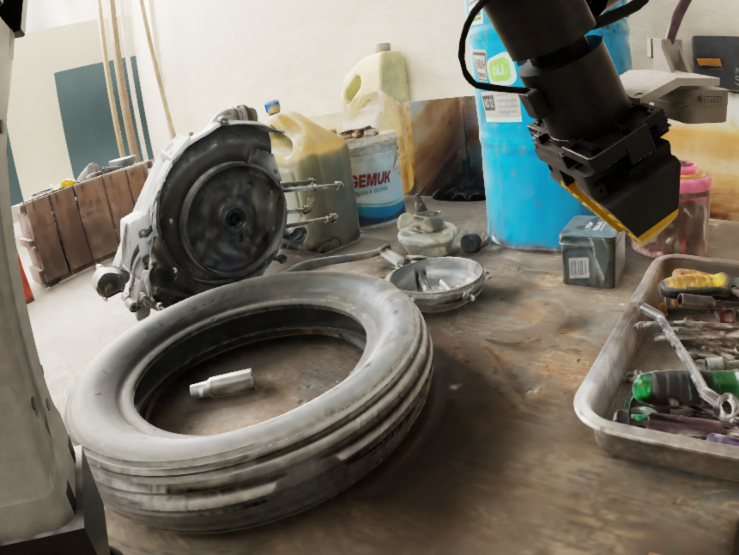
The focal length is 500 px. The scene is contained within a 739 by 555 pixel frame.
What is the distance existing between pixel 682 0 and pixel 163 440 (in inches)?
18.83

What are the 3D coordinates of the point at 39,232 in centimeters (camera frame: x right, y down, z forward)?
(-91.0, -13.2, 116.6)

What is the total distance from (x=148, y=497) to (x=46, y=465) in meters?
0.185

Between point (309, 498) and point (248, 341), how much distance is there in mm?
308

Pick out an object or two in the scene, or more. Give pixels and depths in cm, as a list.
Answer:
- grey engine case (206, 195): 67.4 cm
- tyre (190, 484): 31.4 cm
- wooden crate (57, 221): 120.5 cm

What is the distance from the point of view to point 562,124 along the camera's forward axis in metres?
0.269

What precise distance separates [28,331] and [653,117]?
32.5cm

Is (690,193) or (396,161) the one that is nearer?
(690,193)

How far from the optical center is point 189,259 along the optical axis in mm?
689

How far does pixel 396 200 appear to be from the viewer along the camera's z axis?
1105 millimetres

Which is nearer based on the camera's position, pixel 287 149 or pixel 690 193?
pixel 690 193

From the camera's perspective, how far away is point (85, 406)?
0.404 m

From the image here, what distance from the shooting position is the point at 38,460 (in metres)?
0.157

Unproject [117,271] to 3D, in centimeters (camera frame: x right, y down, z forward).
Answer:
(-38.7, -1.2, 70.0)

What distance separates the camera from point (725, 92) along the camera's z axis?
252 mm

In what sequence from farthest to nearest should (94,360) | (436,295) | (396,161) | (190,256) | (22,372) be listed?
(396,161)
(190,256)
(436,295)
(94,360)
(22,372)

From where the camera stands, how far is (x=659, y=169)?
0.261 meters

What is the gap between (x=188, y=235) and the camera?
2.203 feet
